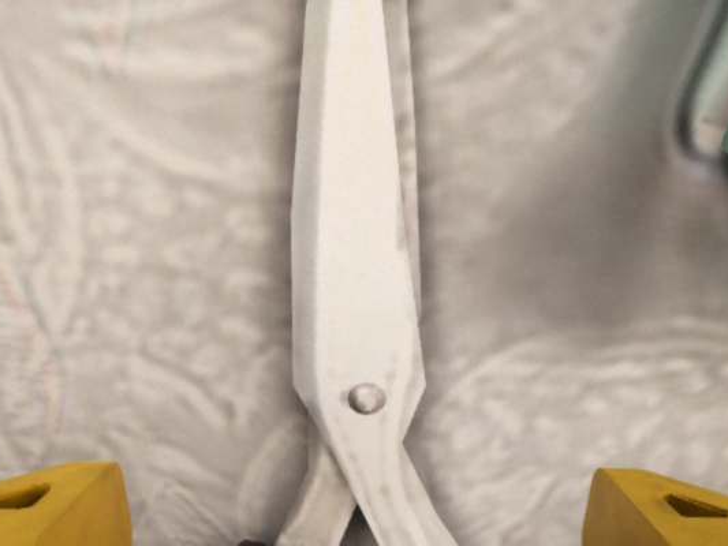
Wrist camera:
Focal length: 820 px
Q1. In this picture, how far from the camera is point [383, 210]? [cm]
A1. I'd estimate 10.5 centimeters.

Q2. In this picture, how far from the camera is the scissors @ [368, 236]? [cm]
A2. I'd estimate 10.6 centimeters.

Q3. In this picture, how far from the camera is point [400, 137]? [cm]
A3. I'd estimate 10.2 centimeters.

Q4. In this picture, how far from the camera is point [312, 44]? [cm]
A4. I'd estimate 9.6 centimeters.

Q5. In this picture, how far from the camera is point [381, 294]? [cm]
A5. I'd estimate 11.0 centimeters.

